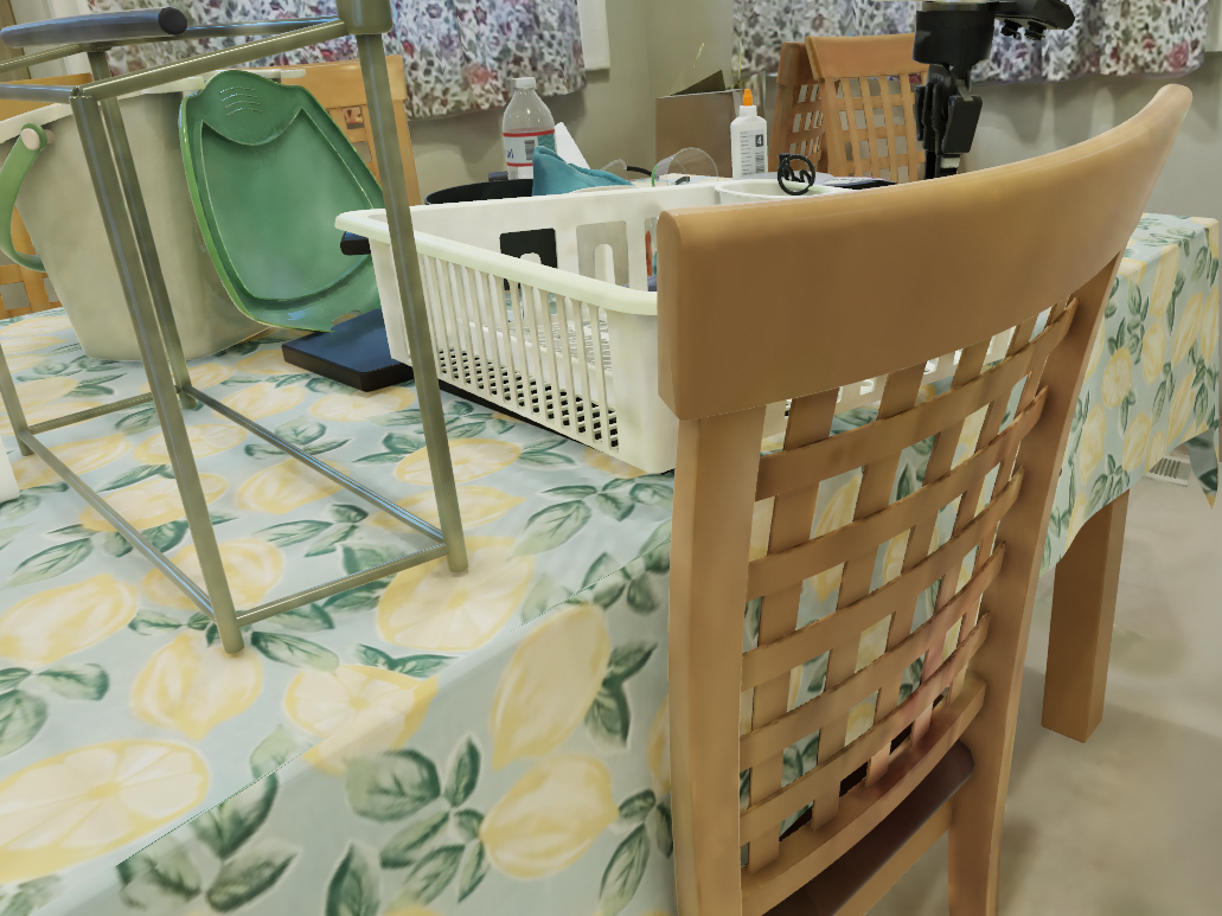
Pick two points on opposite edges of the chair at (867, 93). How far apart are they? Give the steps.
Physical size ≈ 29.0 cm
Edges: (866, 35), (869, 170)
Size in the image = √((869 − 866)² + (170 − 35)²) = 135 px
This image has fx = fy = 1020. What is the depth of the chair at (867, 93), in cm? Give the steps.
Distance from the camera = focal length × physical size / size in the image = 1020 × 29.0 / 135 = 219.1 cm
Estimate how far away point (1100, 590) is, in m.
1.382
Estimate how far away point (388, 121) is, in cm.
44.3
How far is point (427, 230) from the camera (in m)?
0.747
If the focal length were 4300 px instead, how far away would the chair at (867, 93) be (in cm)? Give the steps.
Distance from the camera = focal length × physical size / size in the image = 4300 × 29.0 / 135 = 923.7 cm
